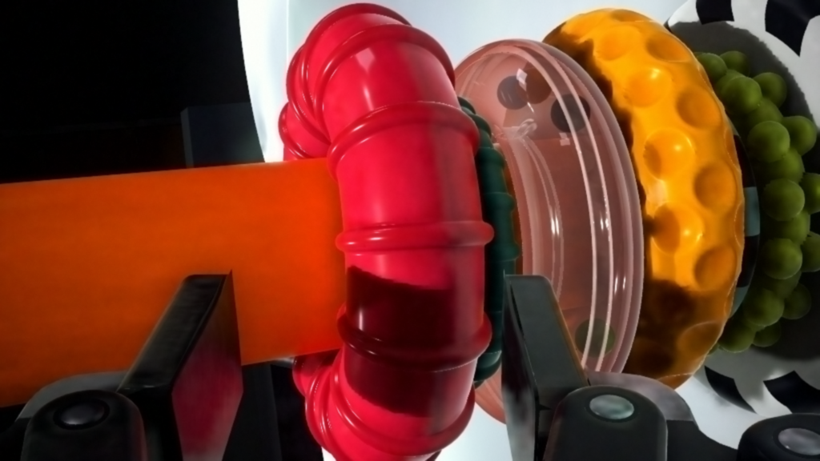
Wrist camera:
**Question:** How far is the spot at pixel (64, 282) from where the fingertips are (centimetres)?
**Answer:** 5.2 cm

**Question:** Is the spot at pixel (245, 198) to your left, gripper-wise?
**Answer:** yes

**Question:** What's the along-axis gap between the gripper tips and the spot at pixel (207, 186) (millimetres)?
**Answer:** 27 mm

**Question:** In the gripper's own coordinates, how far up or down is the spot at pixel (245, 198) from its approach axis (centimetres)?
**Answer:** 1.3 cm up

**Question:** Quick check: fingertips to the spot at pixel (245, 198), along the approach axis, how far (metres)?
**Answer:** 0.025 m

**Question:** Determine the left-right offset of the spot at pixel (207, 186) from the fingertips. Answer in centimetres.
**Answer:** 3.0 cm to the left

